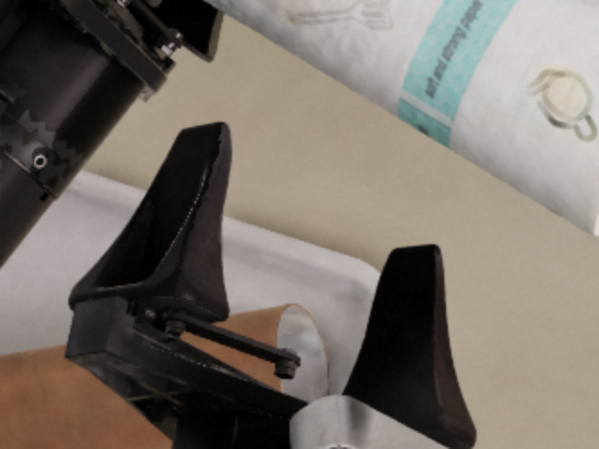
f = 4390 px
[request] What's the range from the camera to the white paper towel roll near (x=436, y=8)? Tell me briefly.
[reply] Estimated at 5.0 ft.
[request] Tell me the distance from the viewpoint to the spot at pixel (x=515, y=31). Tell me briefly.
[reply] Its depth is about 5.0 ft.
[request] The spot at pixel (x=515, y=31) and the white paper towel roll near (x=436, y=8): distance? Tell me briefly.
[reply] Straight line: 0.1 ft.
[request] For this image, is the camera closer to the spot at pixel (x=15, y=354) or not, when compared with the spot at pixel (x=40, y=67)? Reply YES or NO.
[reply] NO.
